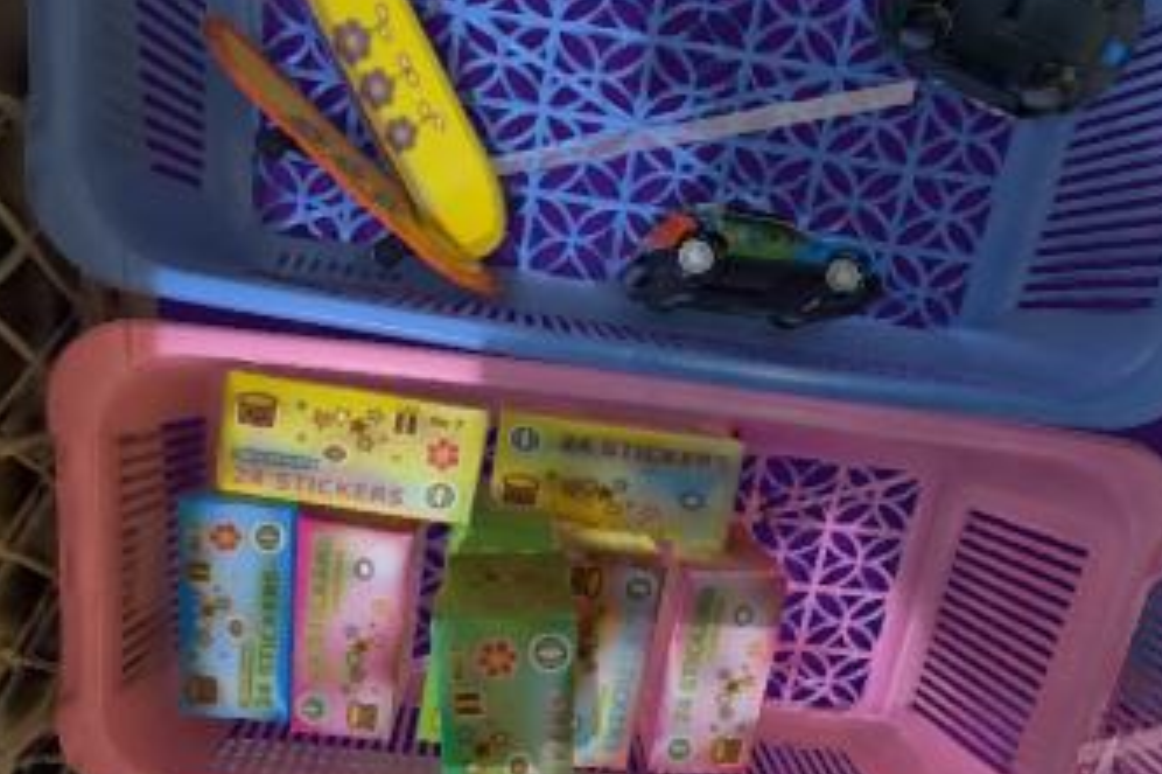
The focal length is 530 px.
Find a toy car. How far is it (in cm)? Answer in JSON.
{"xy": [691, 260], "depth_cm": 13.3}
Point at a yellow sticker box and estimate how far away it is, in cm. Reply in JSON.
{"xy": [670, 474], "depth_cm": 14.0}
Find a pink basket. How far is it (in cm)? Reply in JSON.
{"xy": [1107, 492], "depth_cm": 13.3}
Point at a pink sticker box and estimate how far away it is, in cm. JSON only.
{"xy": [330, 625], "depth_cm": 14.7}
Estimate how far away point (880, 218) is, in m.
0.159
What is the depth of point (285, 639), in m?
0.148
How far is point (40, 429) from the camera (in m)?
0.146
